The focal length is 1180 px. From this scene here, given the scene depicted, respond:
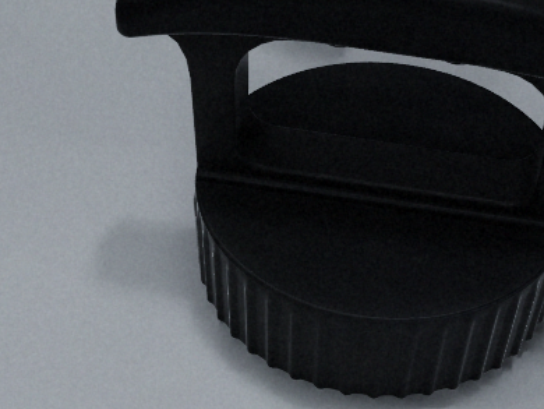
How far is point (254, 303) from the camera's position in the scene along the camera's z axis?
20.0 cm

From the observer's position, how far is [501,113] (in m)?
0.227

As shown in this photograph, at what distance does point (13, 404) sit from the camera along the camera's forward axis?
0.668 feet

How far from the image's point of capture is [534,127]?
22.4 cm

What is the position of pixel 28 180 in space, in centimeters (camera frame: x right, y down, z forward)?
(-4.9, -0.5, 24.3)

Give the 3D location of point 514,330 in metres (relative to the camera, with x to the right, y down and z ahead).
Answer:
(0.042, 0.022, 0.204)

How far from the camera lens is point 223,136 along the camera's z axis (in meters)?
0.206

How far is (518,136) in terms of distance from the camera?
22.2cm

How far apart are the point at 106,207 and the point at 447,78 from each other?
0.072 m

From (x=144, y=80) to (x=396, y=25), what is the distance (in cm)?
9.9

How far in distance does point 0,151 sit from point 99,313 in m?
0.051

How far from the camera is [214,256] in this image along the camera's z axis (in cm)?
20.4

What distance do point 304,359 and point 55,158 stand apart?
77mm

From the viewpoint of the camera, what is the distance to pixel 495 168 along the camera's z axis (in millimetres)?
211

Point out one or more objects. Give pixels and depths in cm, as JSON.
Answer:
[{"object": "black bottle lid", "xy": [389, 191], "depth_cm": 20.7}]
